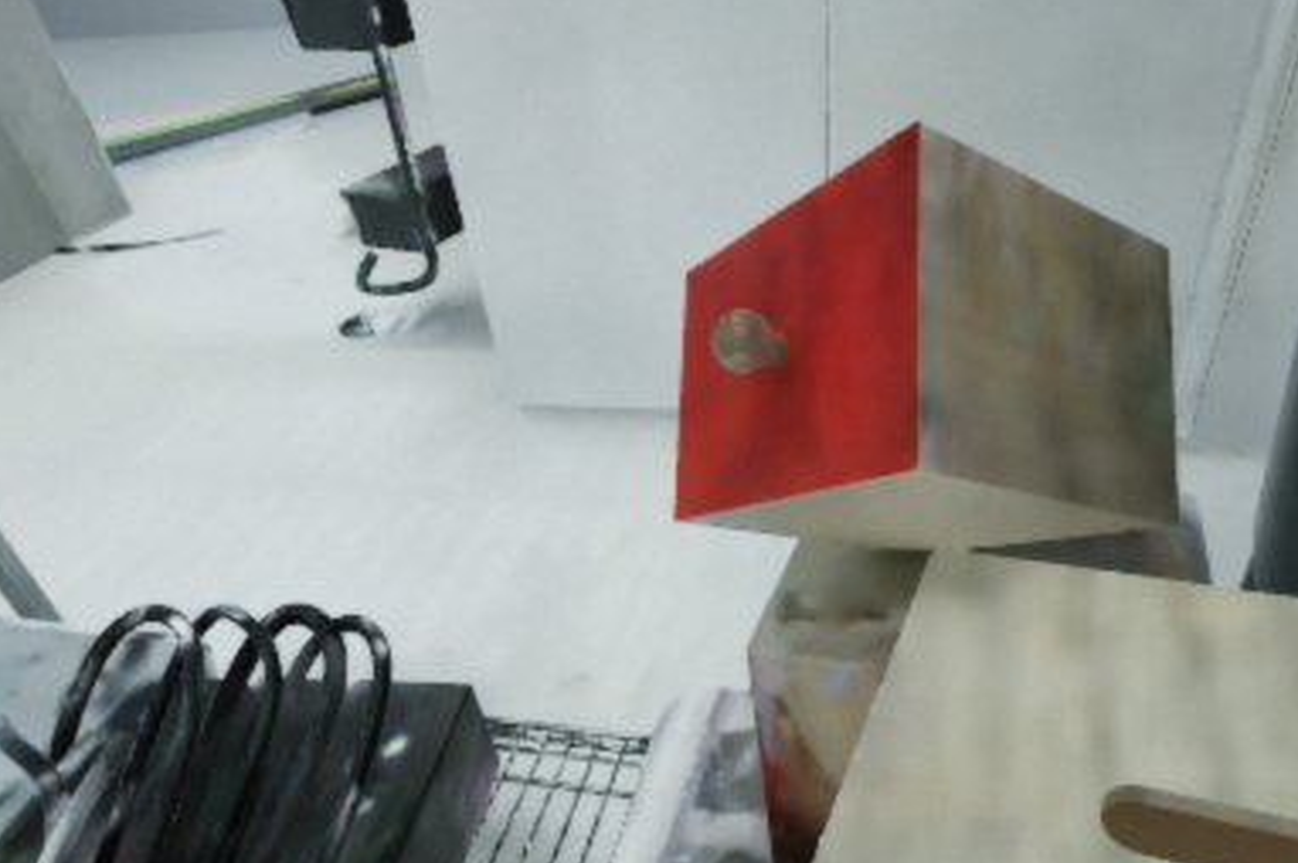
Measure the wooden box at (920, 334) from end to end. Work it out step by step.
Physical span ≈ 15.6 cm
Edge pixels: (683, 334), (1172, 334)
Span in pixels = 1172 - 683 = 489 px
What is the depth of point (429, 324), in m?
1.53
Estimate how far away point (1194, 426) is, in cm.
109.1
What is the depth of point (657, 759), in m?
0.45
